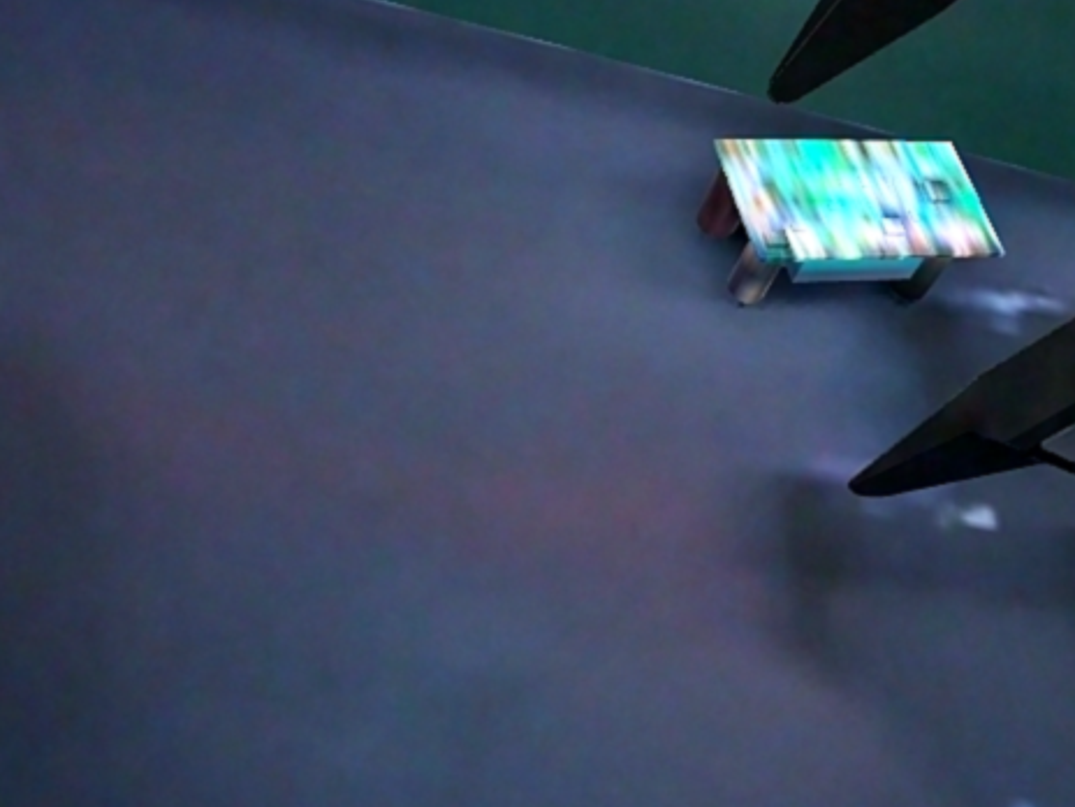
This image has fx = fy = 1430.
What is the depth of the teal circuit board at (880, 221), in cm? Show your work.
Actual size ≈ 6.5 cm
Edges: (697, 221), (988, 221)
Size in pixels = 988 - 697 = 291 px
Depth = focal length × actual size / size in pixels = 1430 × 6.5 / 291 = 31.9 cm
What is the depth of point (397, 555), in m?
0.266
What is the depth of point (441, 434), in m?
0.283
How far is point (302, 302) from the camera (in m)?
0.292
